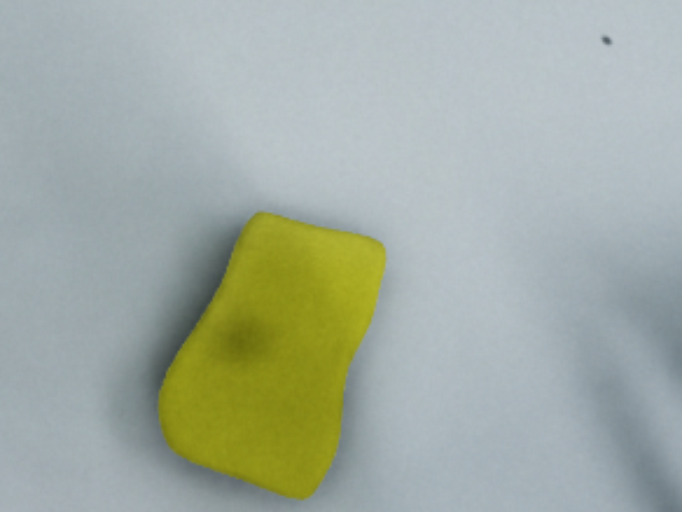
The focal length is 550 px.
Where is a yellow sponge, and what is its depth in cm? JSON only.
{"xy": [272, 375], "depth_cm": 18.8}
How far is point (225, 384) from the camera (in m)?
0.184
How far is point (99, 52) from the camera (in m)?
0.241
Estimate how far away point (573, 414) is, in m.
0.223
